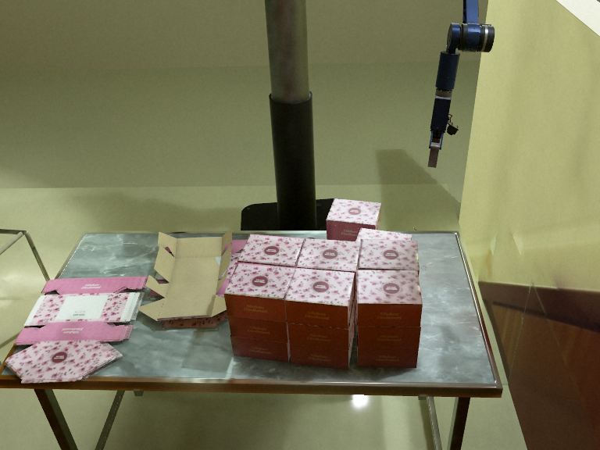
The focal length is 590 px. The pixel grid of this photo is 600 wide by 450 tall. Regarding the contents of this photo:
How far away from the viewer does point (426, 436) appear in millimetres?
2057

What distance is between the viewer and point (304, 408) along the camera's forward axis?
2.174 meters

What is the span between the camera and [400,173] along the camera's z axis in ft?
11.707

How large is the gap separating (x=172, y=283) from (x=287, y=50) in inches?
34.25

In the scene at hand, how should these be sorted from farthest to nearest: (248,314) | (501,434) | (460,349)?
(501,434)
(460,349)
(248,314)

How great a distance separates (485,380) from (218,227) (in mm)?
2045

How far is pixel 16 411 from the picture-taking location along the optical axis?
222.2cm

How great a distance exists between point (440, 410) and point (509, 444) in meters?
0.256

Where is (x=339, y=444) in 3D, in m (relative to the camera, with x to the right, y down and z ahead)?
(0.138, 0.767, 2.043)

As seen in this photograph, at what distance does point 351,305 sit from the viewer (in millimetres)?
1377

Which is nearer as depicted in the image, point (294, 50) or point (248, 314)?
point (248, 314)

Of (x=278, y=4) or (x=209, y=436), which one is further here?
(x=209, y=436)

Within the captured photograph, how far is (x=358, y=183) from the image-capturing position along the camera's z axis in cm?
349.8

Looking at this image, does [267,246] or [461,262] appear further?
[461,262]

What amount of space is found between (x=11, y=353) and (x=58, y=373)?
17.2 cm

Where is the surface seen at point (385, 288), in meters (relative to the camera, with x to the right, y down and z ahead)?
(0.192, 0.143, 1.315)

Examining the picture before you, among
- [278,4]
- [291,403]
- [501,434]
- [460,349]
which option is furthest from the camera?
[291,403]

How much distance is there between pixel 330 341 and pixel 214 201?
2.163 metres

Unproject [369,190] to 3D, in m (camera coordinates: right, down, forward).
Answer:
(0.405, -0.203, 3.427)

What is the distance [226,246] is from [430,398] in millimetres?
860

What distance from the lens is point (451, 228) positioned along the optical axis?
10.094 ft

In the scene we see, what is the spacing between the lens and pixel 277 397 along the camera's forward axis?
222.4 centimetres

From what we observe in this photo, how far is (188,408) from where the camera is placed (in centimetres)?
220.0
